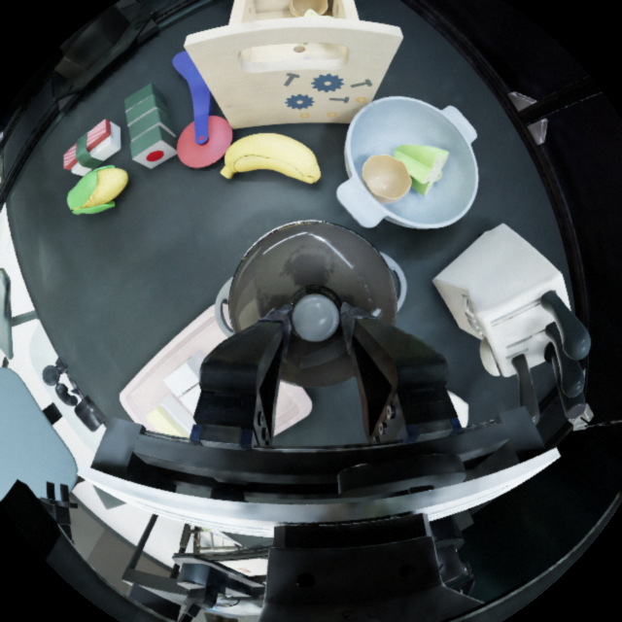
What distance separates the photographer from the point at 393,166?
0.190 m

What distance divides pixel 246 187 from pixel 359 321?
175 mm

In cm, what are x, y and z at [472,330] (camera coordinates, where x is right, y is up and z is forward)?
(15.8, -1.9, 21.0)

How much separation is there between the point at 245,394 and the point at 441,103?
336 millimetres

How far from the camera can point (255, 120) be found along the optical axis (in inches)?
7.31

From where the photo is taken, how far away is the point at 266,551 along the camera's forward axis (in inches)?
12.66

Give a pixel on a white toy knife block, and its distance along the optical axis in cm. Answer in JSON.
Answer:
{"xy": [495, 287], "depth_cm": 14.3}

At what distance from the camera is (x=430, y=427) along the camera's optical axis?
0.208 ft

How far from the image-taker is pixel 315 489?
7.1 centimetres

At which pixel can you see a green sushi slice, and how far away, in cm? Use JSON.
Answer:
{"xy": [161, 149], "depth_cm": 17.6}

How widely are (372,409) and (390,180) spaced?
0.646ft

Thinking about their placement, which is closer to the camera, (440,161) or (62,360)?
(440,161)

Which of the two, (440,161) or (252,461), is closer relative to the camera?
(252,461)

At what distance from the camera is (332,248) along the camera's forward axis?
14.8 centimetres

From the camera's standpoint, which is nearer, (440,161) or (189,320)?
(440,161)

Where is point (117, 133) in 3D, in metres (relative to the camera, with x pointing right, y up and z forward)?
(-0.225, 0.206, 0.177)

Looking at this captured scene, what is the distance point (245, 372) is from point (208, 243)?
7.33 inches

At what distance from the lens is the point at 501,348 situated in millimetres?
140

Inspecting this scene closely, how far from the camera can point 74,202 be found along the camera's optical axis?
0.541 ft

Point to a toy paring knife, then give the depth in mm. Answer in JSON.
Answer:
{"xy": [520, 360], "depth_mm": 130}
